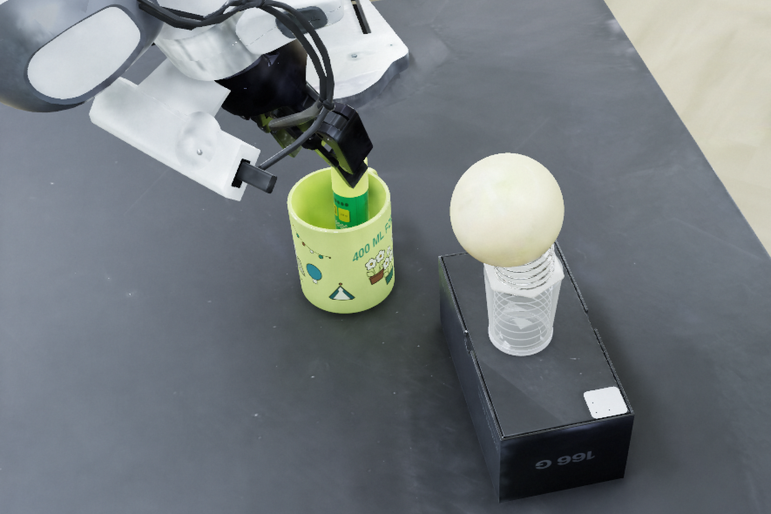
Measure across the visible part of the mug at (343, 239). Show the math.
Actual size ≈ 8.3 cm
Endpoints: (293, 242), (391, 237)
Size in pixels = √((391 - 293)² + (242 - 237)²) = 98 px
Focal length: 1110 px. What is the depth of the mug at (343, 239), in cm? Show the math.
Depth = focal length · actual size / size in pixels = 1110 · 8.3 / 98 = 94.0 cm
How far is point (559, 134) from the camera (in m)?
1.137
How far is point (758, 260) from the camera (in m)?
1.013
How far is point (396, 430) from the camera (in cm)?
89.3
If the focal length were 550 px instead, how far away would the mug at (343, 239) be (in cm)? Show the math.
Depth = focal length · actual size / size in pixels = 550 · 8.3 / 98 = 46.6 cm
